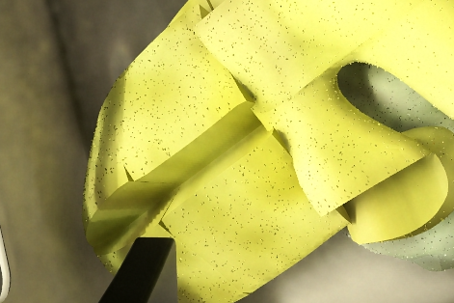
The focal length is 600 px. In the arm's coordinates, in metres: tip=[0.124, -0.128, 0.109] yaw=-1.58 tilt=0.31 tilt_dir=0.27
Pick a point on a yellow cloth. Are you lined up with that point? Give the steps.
Yellow cloth: at (210, 125)
Spot straight below the gripper: (338, 213)
Offset right in the picture ≈ -0.058 m
Offset up in the picture ≈ 0.040 m
Picture right, in the arm's axes = (cos(yaw), sin(yaw)) = (cos(-1.58), sin(-1.58)) = (-0.009, -1.000)
Picture up, in the arm's axes = (-sin(yaw), cos(yaw)) = (1.000, -0.009)
Move = offset right × picture right + offset up × picture up = -0.058 × (-0.009, -1.000) + 0.040 × (1.000, -0.009) = (0.041, 0.058) m
New position = tip + move = (0.124, -0.128) + (0.041, 0.058) = (0.165, -0.070) m
Length of the move = √(0.041² + 0.058²) = 0.071 m
Lined up (within 0.02 m)? 0.071 ≥ 0.02, so no
